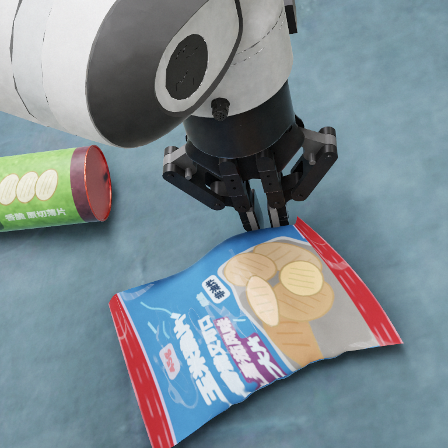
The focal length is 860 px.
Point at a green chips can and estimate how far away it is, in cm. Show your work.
Position in the image: (76, 196)
Endpoints: (49, 151), (57, 225)
Apparent size = √((57 − 49)² + (225 − 151)²) = 74 px
Physical size ≈ 6.4 cm
Distance = focal length × physical size / apparent size = 860 × 6.4 / 74 = 74.4 cm
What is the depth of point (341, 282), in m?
0.63
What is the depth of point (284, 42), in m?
0.51
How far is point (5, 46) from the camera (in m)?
0.40
